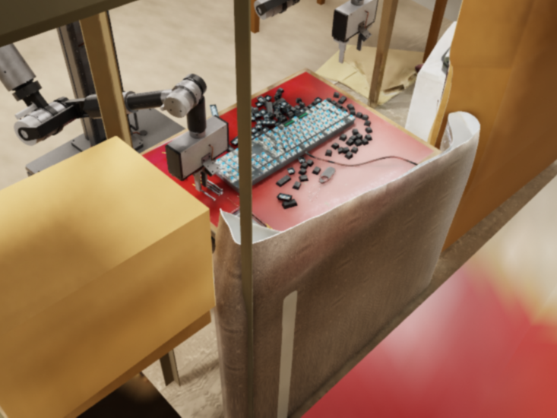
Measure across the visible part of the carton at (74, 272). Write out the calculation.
Physical size ≈ 38.0 cm
Edge pixels: (10, 185), (139, 361)
Size in pixels = √((139 − 10)² + (361 − 185)²) = 218 px
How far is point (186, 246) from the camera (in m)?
1.019
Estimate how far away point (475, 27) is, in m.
1.582
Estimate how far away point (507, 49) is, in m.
1.657
